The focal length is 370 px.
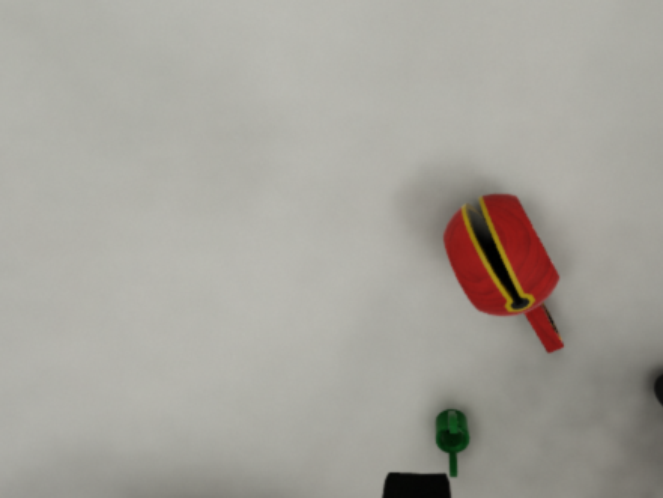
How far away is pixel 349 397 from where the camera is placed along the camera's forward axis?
22.5 cm

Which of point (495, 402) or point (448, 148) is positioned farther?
point (495, 402)

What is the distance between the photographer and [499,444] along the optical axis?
0.704 feet

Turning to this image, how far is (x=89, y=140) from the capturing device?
8.02 inches

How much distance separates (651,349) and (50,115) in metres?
0.318

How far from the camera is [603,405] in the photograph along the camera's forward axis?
0.190 metres

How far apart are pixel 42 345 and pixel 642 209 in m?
0.317

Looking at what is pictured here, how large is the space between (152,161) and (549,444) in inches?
10.09

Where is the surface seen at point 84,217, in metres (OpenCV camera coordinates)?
(-0.112, -0.021, 0.220)

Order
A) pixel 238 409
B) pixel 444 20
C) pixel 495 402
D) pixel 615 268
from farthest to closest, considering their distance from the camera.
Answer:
1. pixel 238 409
2. pixel 495 402
3. pixel 615 268
4. pixel 444 20

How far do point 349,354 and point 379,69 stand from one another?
0.147 metres

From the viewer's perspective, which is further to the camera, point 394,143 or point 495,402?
point 495,402

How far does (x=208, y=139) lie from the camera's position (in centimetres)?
18.8

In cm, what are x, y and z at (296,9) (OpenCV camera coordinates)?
(-1.3, -10.5, 15.5)

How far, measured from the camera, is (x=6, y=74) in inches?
7.91

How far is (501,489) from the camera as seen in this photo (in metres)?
0.226

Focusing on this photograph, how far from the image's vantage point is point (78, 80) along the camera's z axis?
0.634ft
